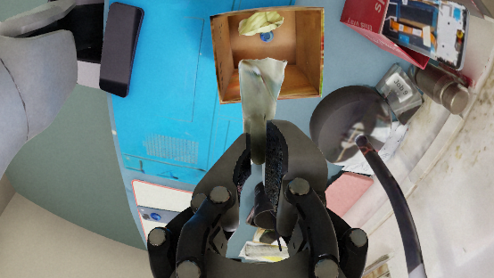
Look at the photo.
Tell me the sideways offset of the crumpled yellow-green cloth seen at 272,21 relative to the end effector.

The side-to-side move that centers the gripper on the crumpled yellow-green cloth seen at 272,21 is 2.1 centimetres to the right.

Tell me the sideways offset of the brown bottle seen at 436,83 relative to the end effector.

The side-to-side move that centers the gripper on the brown bottle seen at 436,83 is 29.1 centimetres to the right.

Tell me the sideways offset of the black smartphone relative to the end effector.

The side-to-side move that centers the gripper on the black smartphone is 23.3 centimetres to the left.

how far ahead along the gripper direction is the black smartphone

The fingertips would draw even with the black smartphone after a forward move of 23.1 centimetres.

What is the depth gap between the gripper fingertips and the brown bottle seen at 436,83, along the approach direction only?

The gripper's remaining advance to be level with the brown bottle seen at 436,83 is 15.2 centimetres.

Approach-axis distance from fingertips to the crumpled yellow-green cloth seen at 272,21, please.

Along the gripper's pointing direction, the crumpled yellow-green cloth seen at 272,21 lies ahead of the fingertips by 20.2 centimetres.

